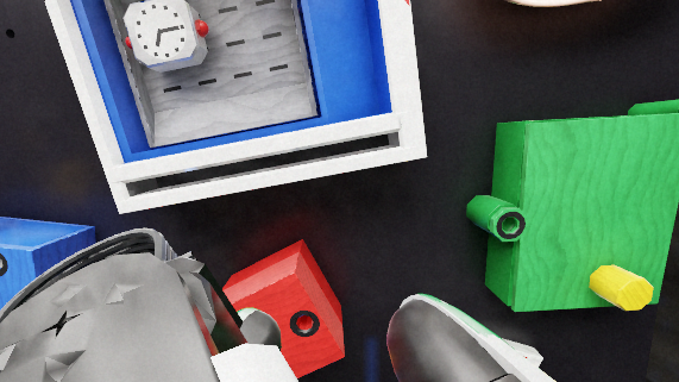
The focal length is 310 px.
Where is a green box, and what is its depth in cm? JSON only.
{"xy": [579, 245], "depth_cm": 17.6}
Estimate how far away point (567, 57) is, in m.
0.184
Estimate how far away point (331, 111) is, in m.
0.153
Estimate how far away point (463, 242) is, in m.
0.211
